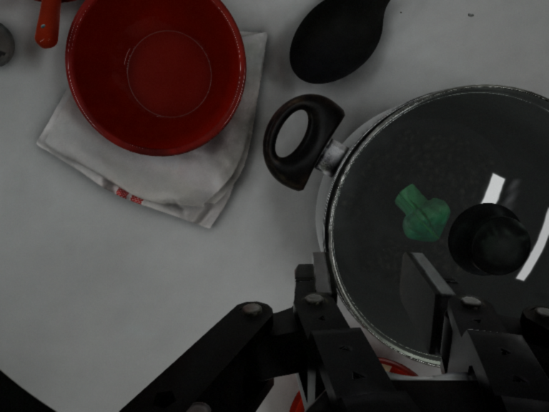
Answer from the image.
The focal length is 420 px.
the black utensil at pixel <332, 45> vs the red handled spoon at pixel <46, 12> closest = The red handled spoon.
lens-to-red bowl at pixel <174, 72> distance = 0.427 metres.
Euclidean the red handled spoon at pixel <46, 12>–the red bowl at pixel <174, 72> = 0.120 metres.
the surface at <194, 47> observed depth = 0.423 metres.
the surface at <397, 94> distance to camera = 0.447 metres.
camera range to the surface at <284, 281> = 0.477 metres.
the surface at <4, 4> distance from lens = 0.427 metres.
